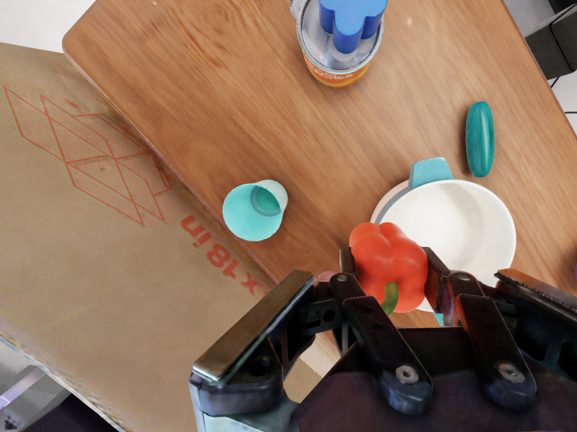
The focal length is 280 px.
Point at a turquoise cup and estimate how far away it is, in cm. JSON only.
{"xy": [251, 216], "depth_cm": 27.4}
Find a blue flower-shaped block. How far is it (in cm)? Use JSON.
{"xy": [351, 5], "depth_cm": 17.3}
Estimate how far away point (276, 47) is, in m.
0.256
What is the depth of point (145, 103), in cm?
26.9
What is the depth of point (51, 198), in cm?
20.9
